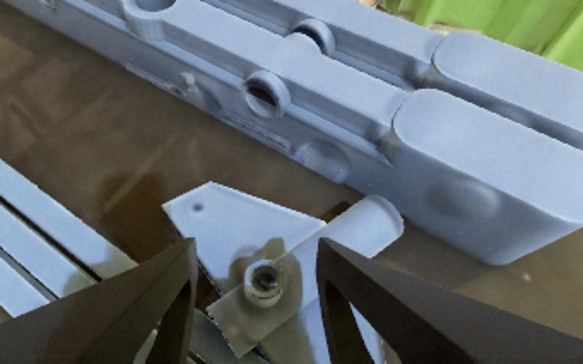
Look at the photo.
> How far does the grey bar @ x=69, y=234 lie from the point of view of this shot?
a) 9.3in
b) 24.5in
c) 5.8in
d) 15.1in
c
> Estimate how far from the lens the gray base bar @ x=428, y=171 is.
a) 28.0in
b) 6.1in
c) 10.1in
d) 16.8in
b
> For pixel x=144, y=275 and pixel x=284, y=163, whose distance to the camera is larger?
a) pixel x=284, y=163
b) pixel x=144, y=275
a
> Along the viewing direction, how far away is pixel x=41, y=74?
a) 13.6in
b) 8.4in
b
